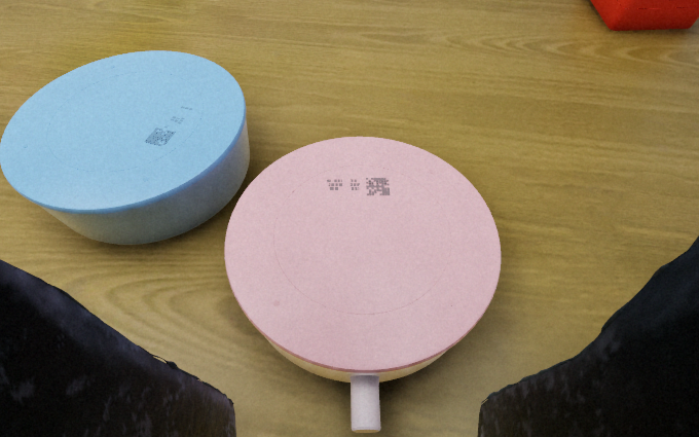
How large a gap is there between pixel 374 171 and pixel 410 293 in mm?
57

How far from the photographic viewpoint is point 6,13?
11.60 inches

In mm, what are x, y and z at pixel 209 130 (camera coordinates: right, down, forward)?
(-62, -39, 174)

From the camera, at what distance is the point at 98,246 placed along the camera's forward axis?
0.178m

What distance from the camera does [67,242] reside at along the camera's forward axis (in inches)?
7.07

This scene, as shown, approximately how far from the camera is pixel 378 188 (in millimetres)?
161

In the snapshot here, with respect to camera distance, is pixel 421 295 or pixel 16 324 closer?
pixel 16 324

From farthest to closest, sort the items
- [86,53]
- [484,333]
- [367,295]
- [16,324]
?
[86,53] > [484,333] > [367,295] > [16,324]

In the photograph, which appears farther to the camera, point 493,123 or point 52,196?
point 493,123

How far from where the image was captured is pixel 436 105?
0.237m

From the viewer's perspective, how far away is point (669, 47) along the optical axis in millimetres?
274

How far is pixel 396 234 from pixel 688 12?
289mm

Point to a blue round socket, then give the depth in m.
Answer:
(171, 126), 0.175 m

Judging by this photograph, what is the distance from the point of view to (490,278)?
0.138 metres

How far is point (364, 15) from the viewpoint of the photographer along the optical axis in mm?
296

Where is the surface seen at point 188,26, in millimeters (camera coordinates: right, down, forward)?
(-116, -138, 286)

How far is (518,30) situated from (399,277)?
0.237 metres

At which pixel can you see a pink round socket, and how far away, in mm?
(361,239), 147 mm

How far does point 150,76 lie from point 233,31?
10.9 centimetres
